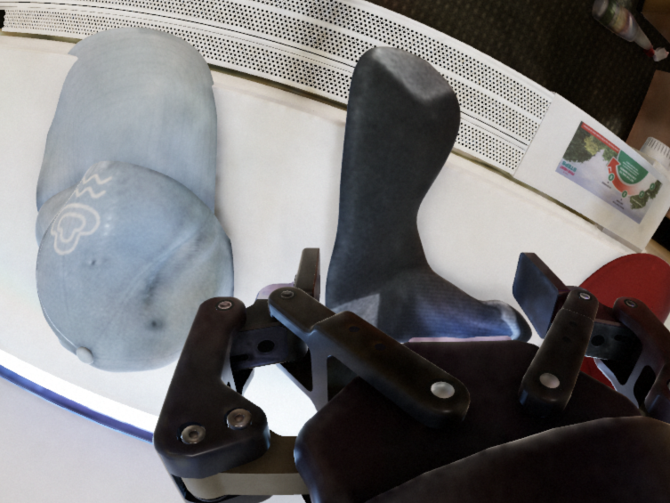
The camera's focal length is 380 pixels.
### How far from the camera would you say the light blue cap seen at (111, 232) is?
Roughly 209 mm.

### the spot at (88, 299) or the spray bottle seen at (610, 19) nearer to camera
The spot at (88, 299).

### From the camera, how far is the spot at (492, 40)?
Roughly 858 mm.

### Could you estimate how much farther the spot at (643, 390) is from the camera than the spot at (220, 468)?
Roughly 25 mm.

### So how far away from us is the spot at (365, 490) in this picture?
Roughly 55 mm.

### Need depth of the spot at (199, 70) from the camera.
Roughly 217 mm.

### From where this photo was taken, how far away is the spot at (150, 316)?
Roughly 239 mm.

